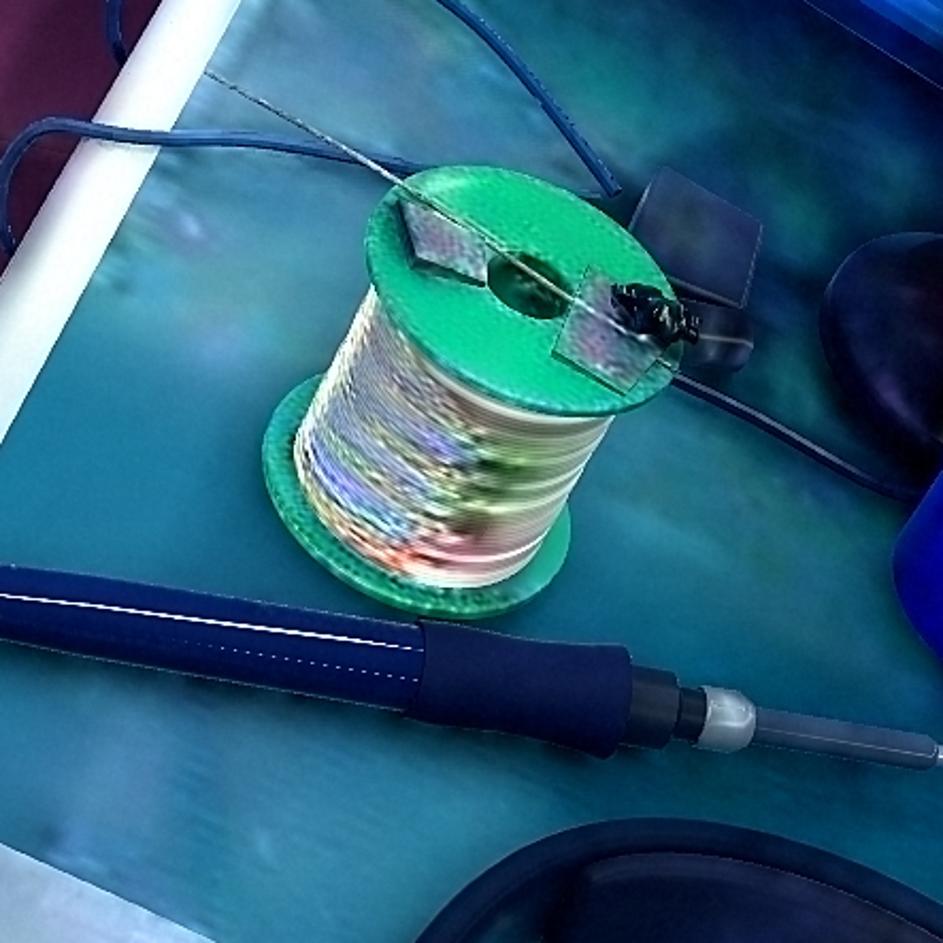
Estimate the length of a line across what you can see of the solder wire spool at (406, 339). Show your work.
Actual span ≈ 8.6 cm
Edges: (329, 571), (464, 166)
Apparent span = √((464 − 329)² + (571 − 166)²) = 427 px
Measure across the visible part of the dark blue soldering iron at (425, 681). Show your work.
Actual span ≈ 1.9 cm
Edges: (420, 721), (434, 621)
Apparent span = √((434 − 420)² + (721 − 621)²) = 101 px
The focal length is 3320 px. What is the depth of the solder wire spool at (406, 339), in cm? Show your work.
Depth = focal length × actual span / apparent span = 3320 × 8.6 / 427 = 66.9 cm
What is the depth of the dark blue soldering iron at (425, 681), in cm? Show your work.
Depth = focal length × actual span / apparent span = 3320 × 1.9 / 101 = 62.5 cm
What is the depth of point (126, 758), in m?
0.610
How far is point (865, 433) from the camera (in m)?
0.770
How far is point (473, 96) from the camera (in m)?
0.803
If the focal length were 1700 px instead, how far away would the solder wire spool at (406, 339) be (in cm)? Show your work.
Depth = focal length × actual span / apparent span = 1700 × 8.6 / 427 = 34.2 cm
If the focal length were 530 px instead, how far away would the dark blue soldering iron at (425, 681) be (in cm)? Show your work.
Depth = focal length × actual span / apparent span = 530 × 1.9 / 101 = 10.0 cm
